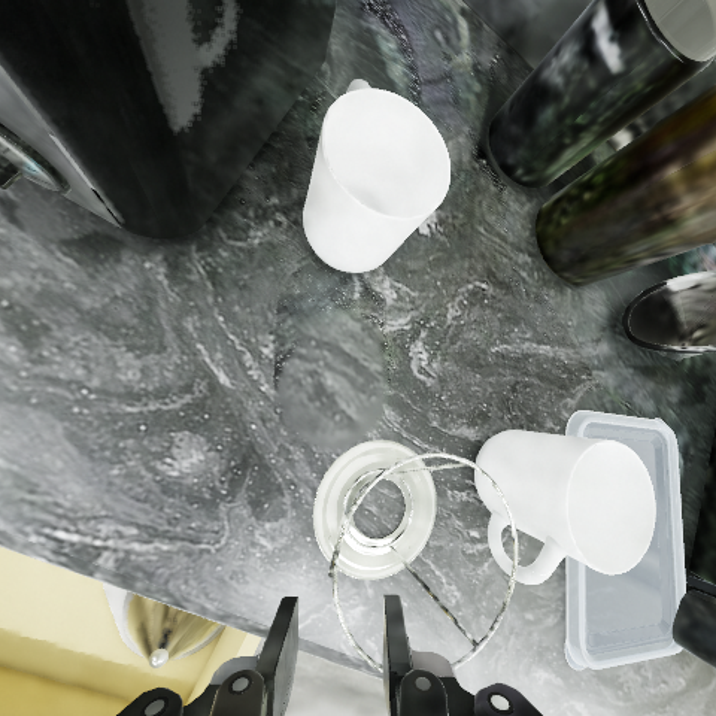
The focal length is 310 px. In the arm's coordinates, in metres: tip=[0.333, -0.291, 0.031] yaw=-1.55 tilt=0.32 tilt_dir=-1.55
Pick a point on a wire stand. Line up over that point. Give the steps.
Wire stand: pixel (393, 552)
Spot straight below the gripper: (305, 524)
Gap right in the picture ≈ 0.065 m
Gap up in the picture ≈ -0.026 m
Picture right, in the arm's axes = (cos(yaw), sin(yaw)) = (cos(-1.55), sin(-1.55)) = (0.021, -1.000)
Picture up, in the arm's axes = (-sin(yaw), cos(yaw)) = (1.000, 0.021)
Move = gap right * picture right + gap up * picture up = 0.065 * (0.021, -1.000) + (-0.026) * (1.000, 0.021) = (-0.025, -0.066) m
New position = tip + move = (0.333, -0.291) + (-0.025, -0.066) = (0.308, -0.357) m
Length of the move = sqrt((-0.025)^2 + (-0.066)^2) = 0.071 m
Lined up already (within 0.02 m)? 0.071 >= 0.02, so no
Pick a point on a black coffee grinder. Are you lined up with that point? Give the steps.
Black coffee grinder: pixel (603, 78)
Spot straight below the gripper: (305, 524)
Gap right in the picture ≈ 0.197 m
Gap up in the picture ≈ 0.321 m
Picture right, in the arm's axes = (cos(yaw), sin(yaw)) = (cos(-1.55), sin(-1.55)) = (0.021, -1.000)
Picture up, in the arm's axes = (-sin(yaw), cos(yaw)) = (1.000, 0.021)
Move = gap right * picture right + gap up * picture up = 0.197 * (0.021, -1.000) + 0.321 * (1.000, 0.021) = (0.325, -0.190) m
New position = tip + move = (0.333, -0.291) + (0.325, -0.190) = (0.658, -0.481) m
Length of the move = sqrt(0.325^2 + (-0.190)^2) = 0.376 m
Lined up (within 0.02 m)? 0.376 >= 0.02, so no
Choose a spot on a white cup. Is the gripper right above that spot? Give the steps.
White cup: pixel (364, 185)
Spot straight below the gripper: (305, 524)
Gap right in the picture ≈ 0.039 m
Gap up in the picture ≈ 0.259 m
Picture right, in the arm's axes = (cos(yaw), sin(yaw)) = (cos(-1.55), sin(-1.55)) = (0.021, -1.000)
Picture up, in the arm's axes = (-sin(yaw), cos(yaw)) = (1.000, 0.021)
Move = gap right * picture right + gap up * picture up = 0.039 * (0.021, -1.000) + 0.259 * (1.000, 0.021) = (0.260, -0.034) m
New position = tip + move = (0.333, -0.291) + (0.260, -0.034) = (0.593, -0.325) m
Length of the move = sqrt(0.260^2 + (-0.034)^2) = 0.262 m
Lined up (within 0.02 m)? 0.262 >= 0.02, so no
